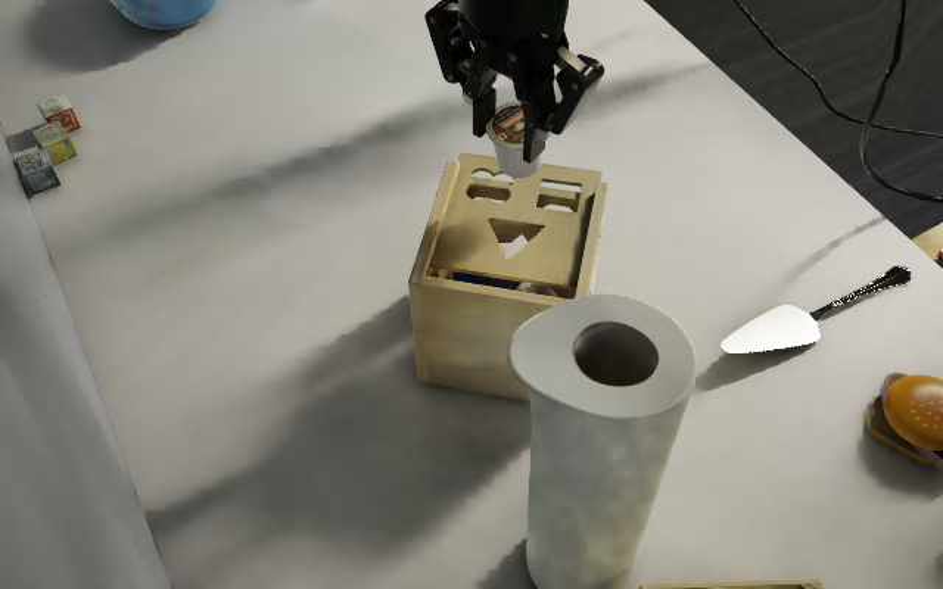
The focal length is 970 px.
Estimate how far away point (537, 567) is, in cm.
71.8
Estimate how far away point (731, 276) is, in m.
0.937
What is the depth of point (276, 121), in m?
1.079
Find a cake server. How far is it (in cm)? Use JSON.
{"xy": [766, 334], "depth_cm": 87.6}
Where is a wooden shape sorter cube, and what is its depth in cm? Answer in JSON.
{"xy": [456, 240], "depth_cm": 79.5}
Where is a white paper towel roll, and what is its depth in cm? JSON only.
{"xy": [587, 486], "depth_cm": 58.2}
